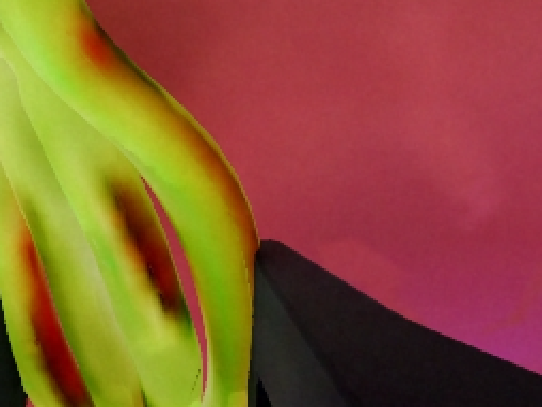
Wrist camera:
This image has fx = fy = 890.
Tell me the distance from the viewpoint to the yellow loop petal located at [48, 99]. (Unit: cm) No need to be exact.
6 cm
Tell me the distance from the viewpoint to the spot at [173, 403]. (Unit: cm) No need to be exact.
9 cm
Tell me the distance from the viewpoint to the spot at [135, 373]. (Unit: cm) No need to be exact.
9 cm
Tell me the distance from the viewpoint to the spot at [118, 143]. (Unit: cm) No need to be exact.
7 cm
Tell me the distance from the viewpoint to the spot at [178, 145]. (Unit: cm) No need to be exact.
7 cm
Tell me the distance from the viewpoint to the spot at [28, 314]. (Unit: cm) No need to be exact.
8 cm
